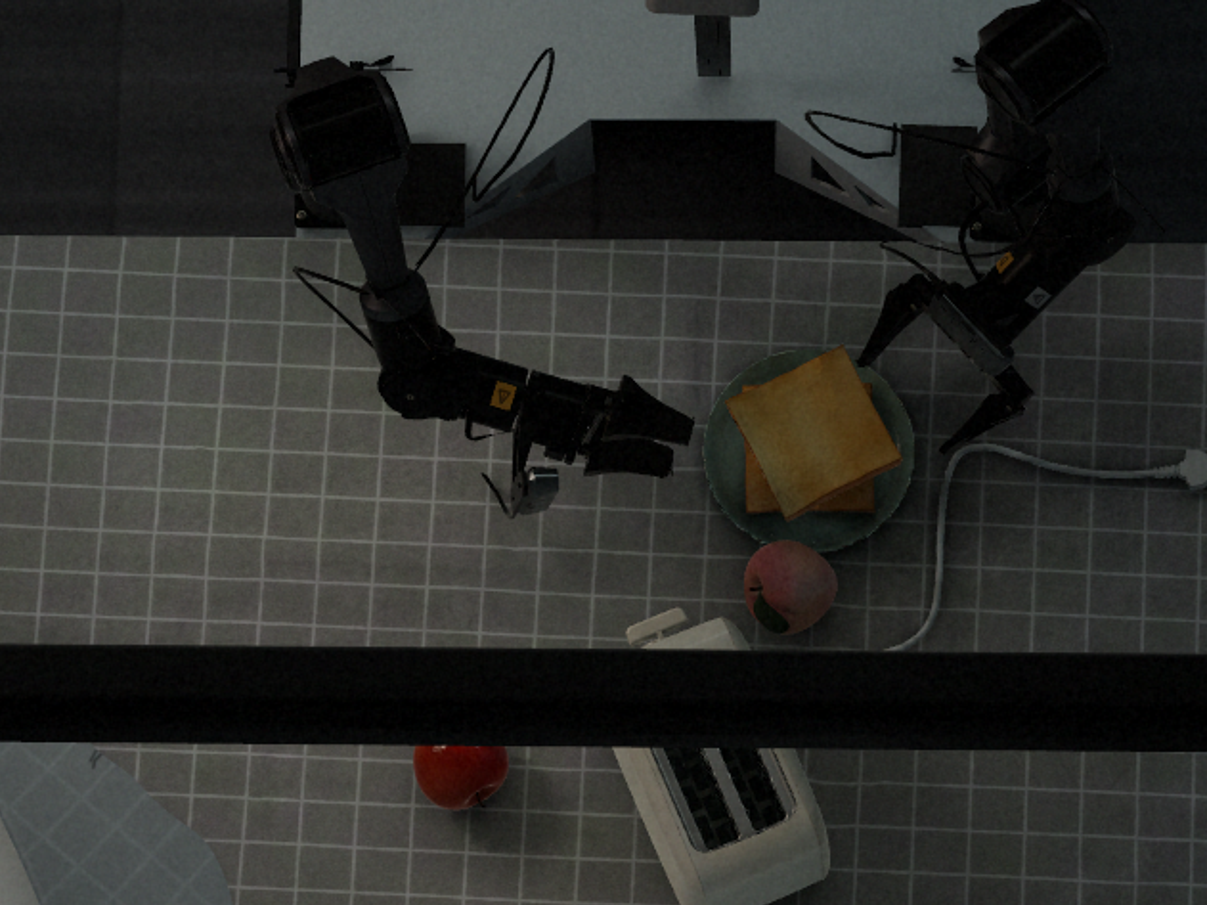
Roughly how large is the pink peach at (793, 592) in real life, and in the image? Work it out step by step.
Actual span ≈ 7.8 cm
Edge pixels: (753, 553), (818, 617)
Span in pixels = √((818 − 753)² + (617 − 553)²) = 91 px
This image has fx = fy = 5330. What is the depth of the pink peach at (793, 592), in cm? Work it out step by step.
Distance = focal length × actual span ÷ span in pixels = 5330 × 7.8 ÷ 91 = 456.9 cm
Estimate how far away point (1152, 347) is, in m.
4.670
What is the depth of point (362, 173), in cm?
430.4
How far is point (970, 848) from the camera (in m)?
4.561
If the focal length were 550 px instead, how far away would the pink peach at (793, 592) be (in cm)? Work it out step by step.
Distance = focal length × actual span ÷ span in pixels = 550 × 7.8 ÷ 91 = 47.1 cm
